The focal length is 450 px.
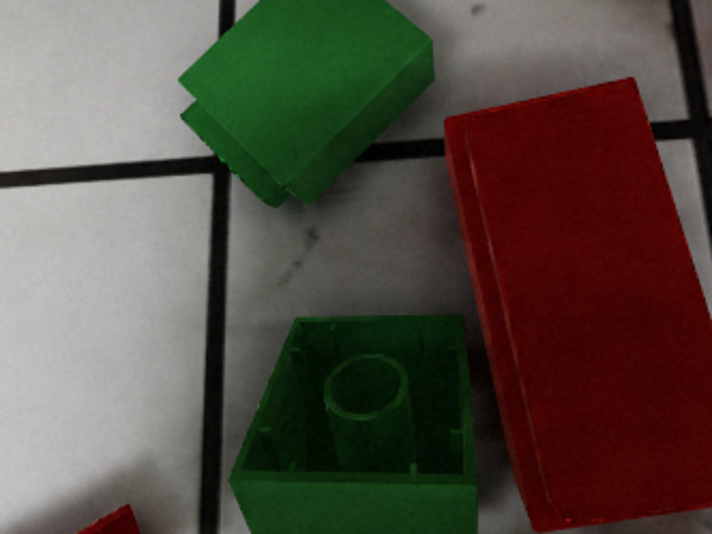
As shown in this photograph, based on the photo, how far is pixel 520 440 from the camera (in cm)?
6.6

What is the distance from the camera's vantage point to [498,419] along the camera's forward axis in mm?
85

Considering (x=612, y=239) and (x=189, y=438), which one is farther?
(x=189, y=438)

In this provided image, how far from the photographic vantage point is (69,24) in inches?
4.48

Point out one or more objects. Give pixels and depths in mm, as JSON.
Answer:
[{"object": "green toy brick", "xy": [288, 73], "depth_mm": 83}]

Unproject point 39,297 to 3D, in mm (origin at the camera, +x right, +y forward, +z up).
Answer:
(-67, 108, -5)

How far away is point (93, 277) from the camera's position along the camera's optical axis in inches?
4.16

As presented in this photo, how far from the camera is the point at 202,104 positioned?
0.283 feet

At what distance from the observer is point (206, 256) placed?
100mm

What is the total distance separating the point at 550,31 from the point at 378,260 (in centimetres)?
6.1

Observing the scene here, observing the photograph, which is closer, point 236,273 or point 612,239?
point 612,239

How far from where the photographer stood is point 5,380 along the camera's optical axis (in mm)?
107

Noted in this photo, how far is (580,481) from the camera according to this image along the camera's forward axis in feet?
0.196

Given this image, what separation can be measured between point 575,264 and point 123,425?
0.303 feet

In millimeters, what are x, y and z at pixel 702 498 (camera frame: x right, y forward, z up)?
(45, 56, -29)

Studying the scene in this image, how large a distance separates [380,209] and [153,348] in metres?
0.055

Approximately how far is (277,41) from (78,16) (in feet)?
0.209

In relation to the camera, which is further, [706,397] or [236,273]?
[236,273]
